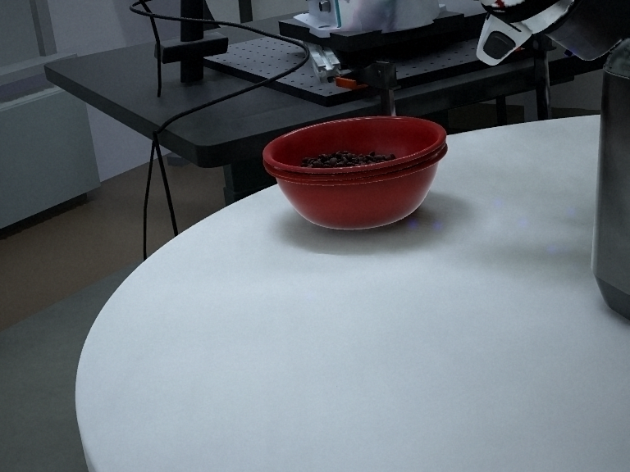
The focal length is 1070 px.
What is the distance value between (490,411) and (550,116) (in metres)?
0.717

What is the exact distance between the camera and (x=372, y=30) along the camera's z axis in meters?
1.318

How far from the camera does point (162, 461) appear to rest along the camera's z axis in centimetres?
61.0

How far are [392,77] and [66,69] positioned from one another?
2.336 ft

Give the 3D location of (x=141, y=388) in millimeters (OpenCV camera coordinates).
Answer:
(-113, 100, 698)

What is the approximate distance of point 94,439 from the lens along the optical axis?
0.642 metres

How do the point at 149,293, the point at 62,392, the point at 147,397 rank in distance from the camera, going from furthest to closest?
the point at 62,392 → the point at 149,293 → the point at 147,397

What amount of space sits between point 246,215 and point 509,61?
0.463m

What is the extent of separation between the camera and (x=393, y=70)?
1.162 m

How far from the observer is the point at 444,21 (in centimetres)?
135.4

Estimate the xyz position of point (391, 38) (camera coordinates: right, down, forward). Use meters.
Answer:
(0.095, -0.246, 1.326)

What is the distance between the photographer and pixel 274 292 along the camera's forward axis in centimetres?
82.3

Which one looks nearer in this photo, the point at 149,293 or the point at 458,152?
the point at 149,293

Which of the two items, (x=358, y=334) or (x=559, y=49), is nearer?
(x=358, y=334)

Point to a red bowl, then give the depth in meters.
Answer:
[408, 146], 1.001 meters

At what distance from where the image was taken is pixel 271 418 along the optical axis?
0.643 meters

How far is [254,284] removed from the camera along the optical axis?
843 millimetres

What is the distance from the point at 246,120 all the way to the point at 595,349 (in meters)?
0.611
